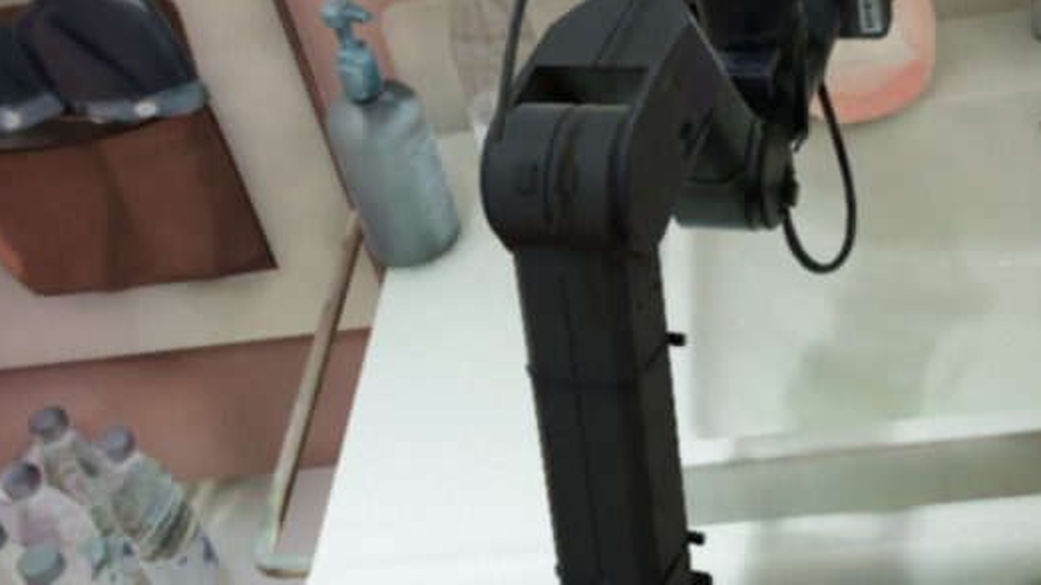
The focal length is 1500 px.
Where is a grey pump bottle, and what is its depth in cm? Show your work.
Location: (403, 142)
Edges: (348, 191), (440, 157)
Size in the image = sqrt((440 - 348)^2 + (191 - 157)^2) = 98 px
Physical size ≈ 7.2 cm
Distance = focal length * physical size / size in the image = 1500 * 7.2 / 98 = 110.2 cm
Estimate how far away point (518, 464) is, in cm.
95.9
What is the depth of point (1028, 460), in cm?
84.1
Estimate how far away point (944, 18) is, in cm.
117.5
